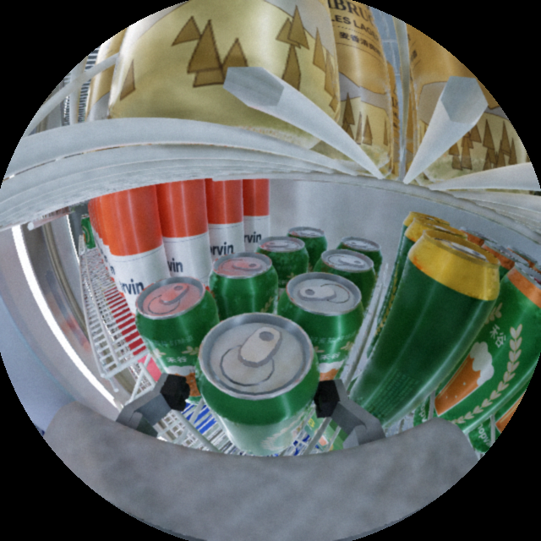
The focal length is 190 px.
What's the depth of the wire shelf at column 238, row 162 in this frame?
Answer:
0.066 metres or so.
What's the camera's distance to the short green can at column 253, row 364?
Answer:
It's 0.080 metres away.
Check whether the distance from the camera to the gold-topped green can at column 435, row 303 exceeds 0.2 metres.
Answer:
No
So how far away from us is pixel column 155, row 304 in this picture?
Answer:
0.118 metres.
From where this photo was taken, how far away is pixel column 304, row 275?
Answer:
Somewhere near 0.153 metres.
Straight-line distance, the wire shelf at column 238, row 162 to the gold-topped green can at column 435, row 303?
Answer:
Best guess: 0.107 metres.
